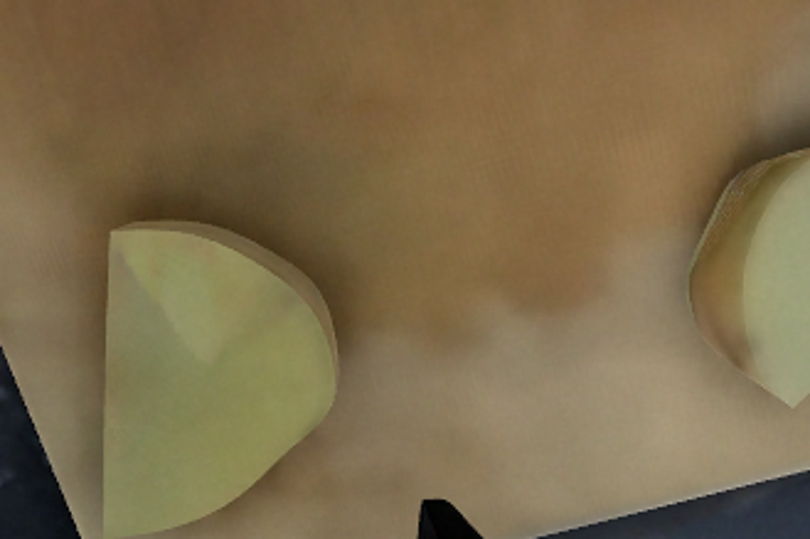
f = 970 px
The real-world width of the large potato slice seen at (x=203, y=353) is close to 4 cm.
From the thick potato end slice seen at (x=789, y=326) to the large potato slice seen at (x=203, y=353) it is 9 cm.
